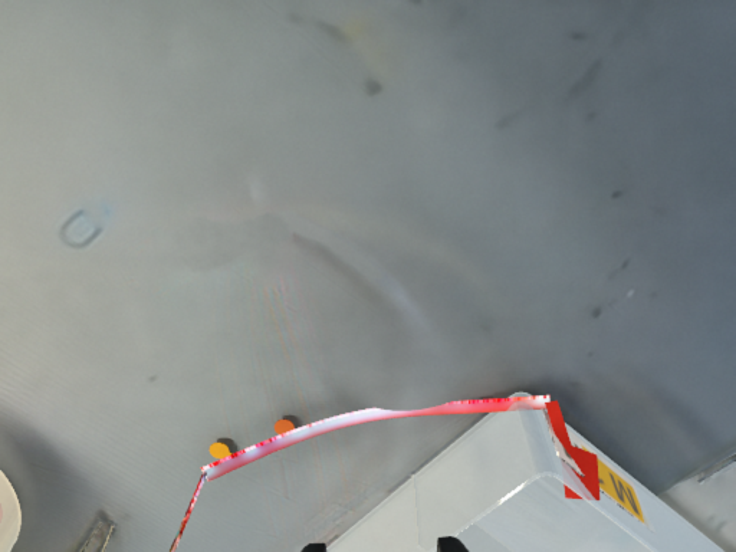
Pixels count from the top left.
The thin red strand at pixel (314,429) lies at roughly 0.190 meters from the camera.
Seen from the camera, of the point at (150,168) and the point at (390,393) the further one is the point at (390,393).
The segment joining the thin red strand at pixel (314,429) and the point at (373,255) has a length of 0.049 meters.
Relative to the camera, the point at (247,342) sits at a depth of 0.192 meters.
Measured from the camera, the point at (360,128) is 0.166 meters away.
